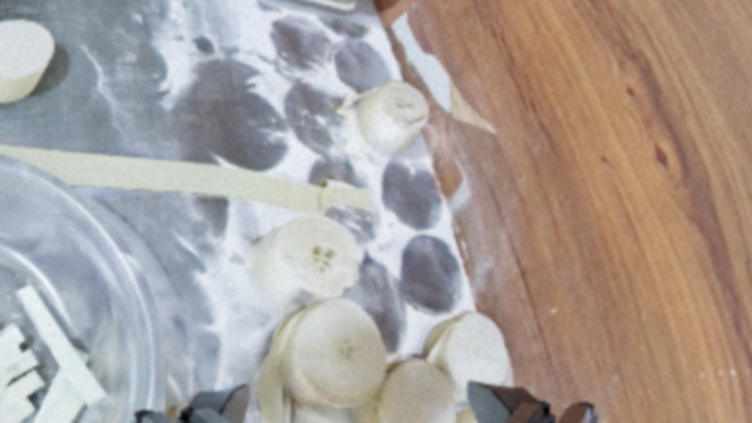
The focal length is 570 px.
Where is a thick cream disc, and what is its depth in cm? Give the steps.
Position in the image: (332, 355)
Endpoints: (255, 394), (379, 329)
Size in the image = sqrt((379 - 255)^2 + (394 - 329)^2) = 140 px
Physical size ≈ 11.1 cm
Depth = focal length * physical size / size in the image = 570 * 11.1 / 140 = 45.2 cm
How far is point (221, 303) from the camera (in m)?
0.43
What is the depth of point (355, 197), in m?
0.54
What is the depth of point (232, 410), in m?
0.19
